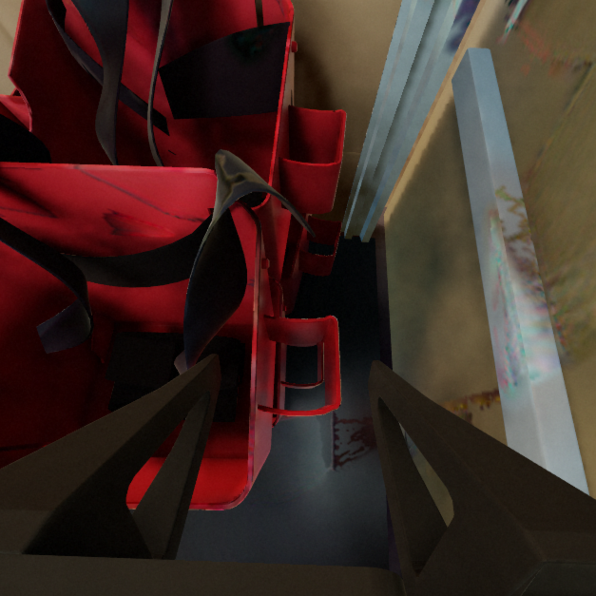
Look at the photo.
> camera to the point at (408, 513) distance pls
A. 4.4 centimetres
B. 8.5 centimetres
B
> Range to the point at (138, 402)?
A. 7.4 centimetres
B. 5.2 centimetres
A
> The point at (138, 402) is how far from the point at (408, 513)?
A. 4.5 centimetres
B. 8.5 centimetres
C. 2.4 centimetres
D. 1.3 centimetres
B
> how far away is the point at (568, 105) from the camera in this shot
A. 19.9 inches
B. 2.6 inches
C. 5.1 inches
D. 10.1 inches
C
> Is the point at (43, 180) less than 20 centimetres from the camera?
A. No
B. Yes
B
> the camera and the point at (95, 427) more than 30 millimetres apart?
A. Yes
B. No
A
